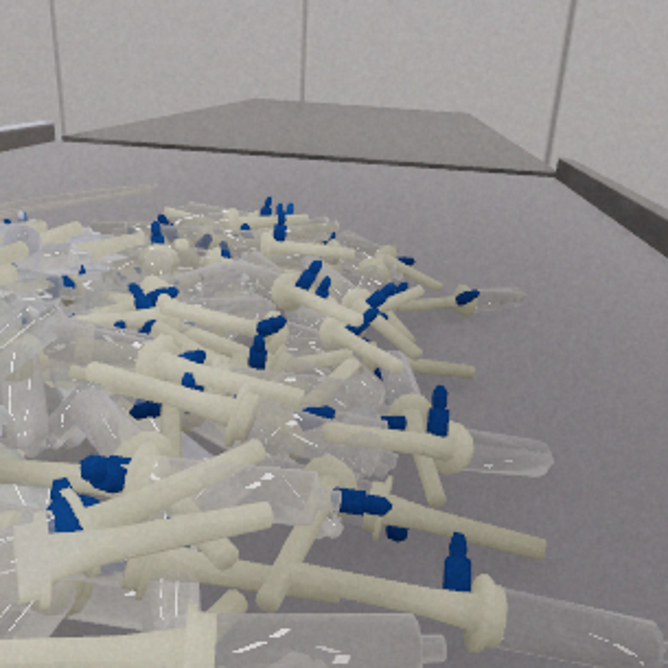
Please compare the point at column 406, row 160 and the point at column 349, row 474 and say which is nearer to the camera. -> the point at column 349, row 474
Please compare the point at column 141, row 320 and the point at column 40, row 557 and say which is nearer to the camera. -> the point at column 40, row 557
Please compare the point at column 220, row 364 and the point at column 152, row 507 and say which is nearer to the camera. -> the point at column 152, row 507
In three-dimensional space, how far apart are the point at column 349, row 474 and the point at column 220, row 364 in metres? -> 0.064 m
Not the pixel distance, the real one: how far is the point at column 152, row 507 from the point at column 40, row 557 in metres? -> 0.031 m
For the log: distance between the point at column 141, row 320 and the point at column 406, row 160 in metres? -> 0.888 m
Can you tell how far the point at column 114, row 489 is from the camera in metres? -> 0.167 m
